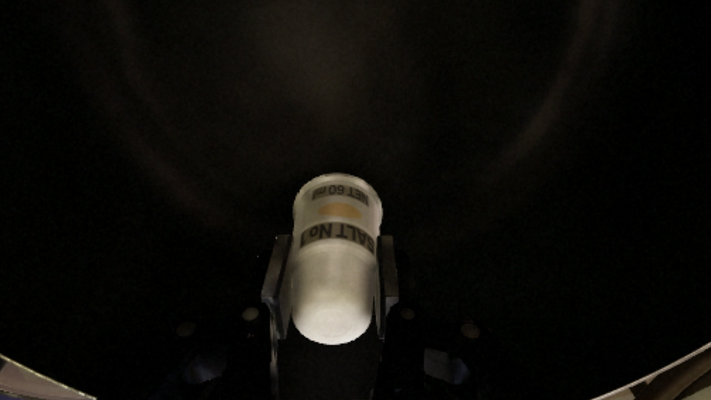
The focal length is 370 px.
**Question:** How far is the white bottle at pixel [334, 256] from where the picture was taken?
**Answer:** roughly 13.5 centimetres

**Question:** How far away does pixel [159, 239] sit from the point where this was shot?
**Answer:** roughly 17.1 centimetres

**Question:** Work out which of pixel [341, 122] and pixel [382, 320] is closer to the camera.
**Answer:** pixel [382, 320]

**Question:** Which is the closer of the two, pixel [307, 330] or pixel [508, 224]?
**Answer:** pixel [307, 330]

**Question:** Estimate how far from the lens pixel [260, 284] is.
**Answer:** roughly 13.4 centimetres

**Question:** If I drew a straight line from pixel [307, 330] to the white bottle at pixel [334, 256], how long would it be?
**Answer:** roughly 2.7 centimetres

